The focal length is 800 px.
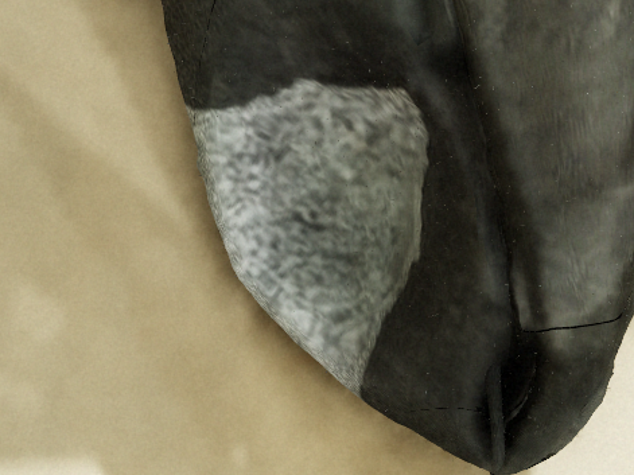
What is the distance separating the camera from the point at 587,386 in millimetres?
115

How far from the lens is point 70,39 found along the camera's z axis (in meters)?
0.161

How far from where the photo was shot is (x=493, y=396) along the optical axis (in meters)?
0.118

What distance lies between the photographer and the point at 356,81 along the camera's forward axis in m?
0.120

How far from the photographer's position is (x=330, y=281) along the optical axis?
0.146 metres

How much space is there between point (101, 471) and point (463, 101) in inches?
4.22

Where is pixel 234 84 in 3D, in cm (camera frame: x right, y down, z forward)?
(-1.2, -2.4, 13.1)

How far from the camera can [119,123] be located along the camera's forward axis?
16.1 centimetres

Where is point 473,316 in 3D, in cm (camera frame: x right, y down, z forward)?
(2.2, 1.1, 11.2)

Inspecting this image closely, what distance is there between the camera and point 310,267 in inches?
5.83

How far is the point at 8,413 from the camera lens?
0.166 m

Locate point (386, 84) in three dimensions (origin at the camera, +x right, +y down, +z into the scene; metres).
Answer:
(0.010, -0.022, 0.114)

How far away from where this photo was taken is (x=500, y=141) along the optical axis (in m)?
0.097
